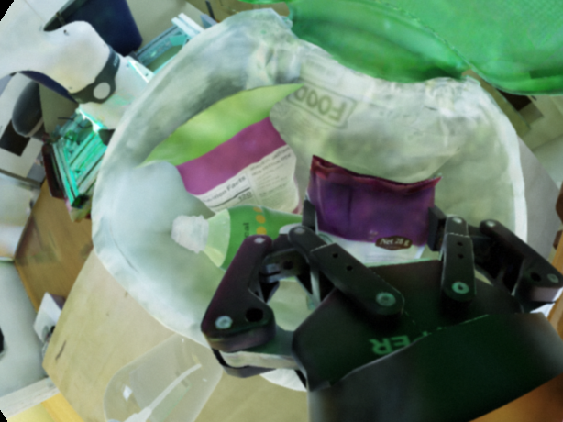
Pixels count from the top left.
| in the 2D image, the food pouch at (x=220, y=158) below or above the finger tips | above |
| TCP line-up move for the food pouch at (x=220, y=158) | 9.9 cm to the left, 3.1 cm up |
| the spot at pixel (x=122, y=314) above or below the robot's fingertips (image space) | below |
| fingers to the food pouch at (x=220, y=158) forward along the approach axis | 1.8 cm |
